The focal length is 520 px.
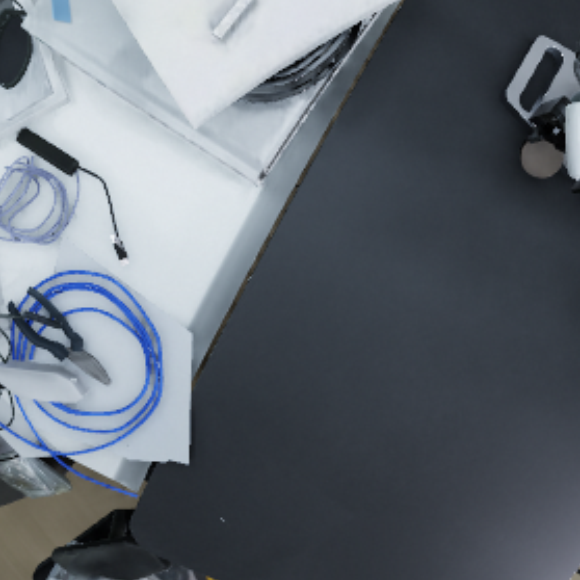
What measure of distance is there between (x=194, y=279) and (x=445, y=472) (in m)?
0.418

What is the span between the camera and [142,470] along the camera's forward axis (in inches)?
26.44

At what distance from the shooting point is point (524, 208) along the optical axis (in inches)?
23.50

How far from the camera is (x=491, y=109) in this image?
1.891ft

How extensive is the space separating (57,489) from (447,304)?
790 millimetres

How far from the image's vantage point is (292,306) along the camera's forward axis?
61.1 centimetres

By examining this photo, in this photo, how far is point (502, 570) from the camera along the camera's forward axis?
0.686 m

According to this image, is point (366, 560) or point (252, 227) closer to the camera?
point (252, 227)

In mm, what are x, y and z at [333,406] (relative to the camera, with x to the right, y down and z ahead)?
(52, 145, 632)

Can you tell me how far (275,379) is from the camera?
2.050ft

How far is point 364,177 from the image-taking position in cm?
58.8

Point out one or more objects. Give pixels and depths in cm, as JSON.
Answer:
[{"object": "black usb adapter", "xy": [53, 156], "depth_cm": 58.3}, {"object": "blue cable coil", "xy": [90, 285], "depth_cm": 62.0}, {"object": "pliers", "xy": [94, 368], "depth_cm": 63.6}]

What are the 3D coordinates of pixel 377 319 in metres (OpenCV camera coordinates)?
(0.104, 0.036, 0.615)

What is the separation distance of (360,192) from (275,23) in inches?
9.39

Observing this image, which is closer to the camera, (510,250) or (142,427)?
(510,250)

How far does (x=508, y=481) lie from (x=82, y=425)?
59.5 cm

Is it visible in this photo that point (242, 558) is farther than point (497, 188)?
Yes

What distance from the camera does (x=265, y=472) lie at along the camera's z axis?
2.118ft
